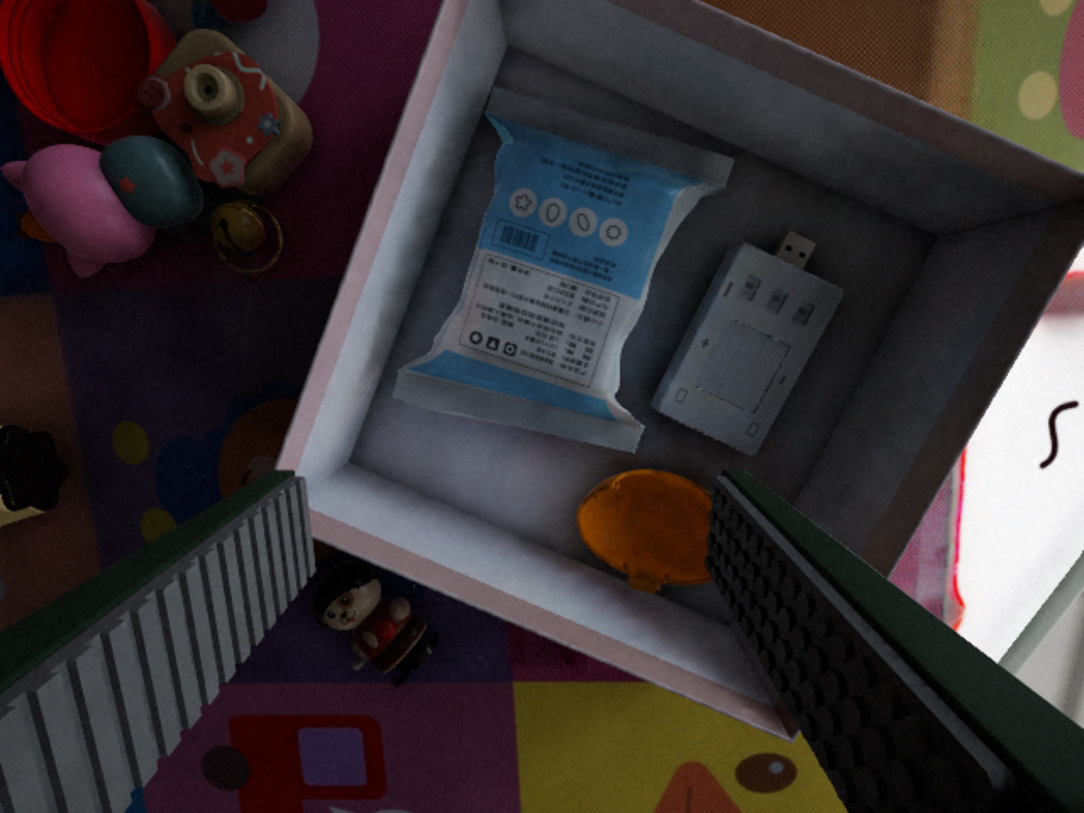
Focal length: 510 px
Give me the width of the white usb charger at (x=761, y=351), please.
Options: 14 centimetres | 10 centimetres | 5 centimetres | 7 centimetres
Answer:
5 centimetres
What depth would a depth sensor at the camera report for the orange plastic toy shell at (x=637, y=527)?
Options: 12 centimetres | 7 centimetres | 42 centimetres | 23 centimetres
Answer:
23 centimetres
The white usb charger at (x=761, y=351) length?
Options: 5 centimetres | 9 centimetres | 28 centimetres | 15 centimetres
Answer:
9 centimetres
